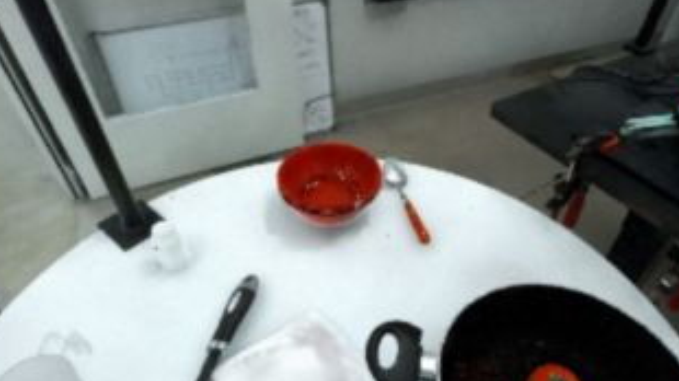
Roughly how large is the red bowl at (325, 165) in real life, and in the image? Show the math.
Real size ≈ 16.4 cm
Edge pixels: (275, 176), (380, 176)
Size in the image = 380 − 275 = 105 px
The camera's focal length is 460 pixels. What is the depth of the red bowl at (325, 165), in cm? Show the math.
Depth = focal length × real size ÷ size in the image = 460 × 16.4 ÷ 105 = 71.8 cm
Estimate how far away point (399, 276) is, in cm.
65.8
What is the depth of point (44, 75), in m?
1.501
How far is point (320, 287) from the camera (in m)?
0.644
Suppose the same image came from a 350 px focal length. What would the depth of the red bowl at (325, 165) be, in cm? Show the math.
Depth = focal length × real size ÷ size in the image = 350 × 16.4 ÷ 105 = 54.7 cm
